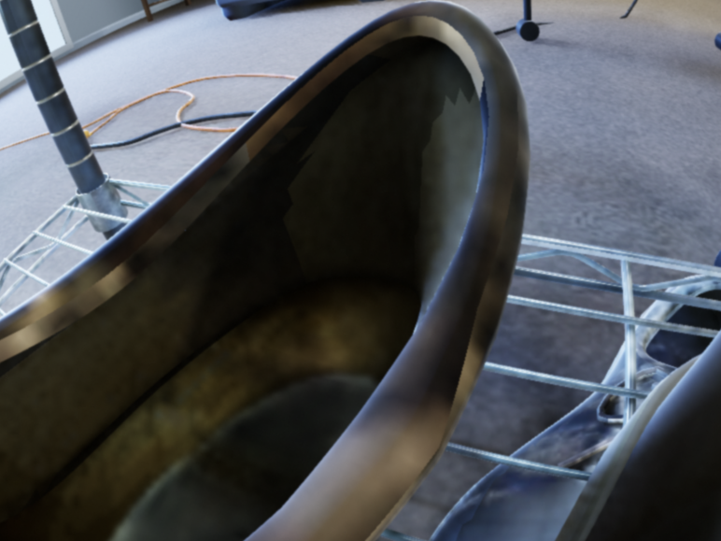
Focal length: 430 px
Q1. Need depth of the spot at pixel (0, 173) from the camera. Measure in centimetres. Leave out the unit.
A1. 77.6

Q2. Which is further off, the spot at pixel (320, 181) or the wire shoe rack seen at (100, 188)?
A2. wire shoe rack seen at (100, 188)

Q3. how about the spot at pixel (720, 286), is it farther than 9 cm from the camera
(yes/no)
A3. Yes

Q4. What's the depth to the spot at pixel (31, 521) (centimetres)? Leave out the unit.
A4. 7.3

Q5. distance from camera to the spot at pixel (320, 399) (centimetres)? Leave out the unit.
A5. 9.4

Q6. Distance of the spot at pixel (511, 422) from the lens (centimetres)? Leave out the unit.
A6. 25.7

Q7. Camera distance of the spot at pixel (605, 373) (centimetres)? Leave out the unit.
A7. 26.7

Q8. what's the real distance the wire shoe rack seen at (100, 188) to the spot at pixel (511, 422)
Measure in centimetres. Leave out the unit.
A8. 32.0

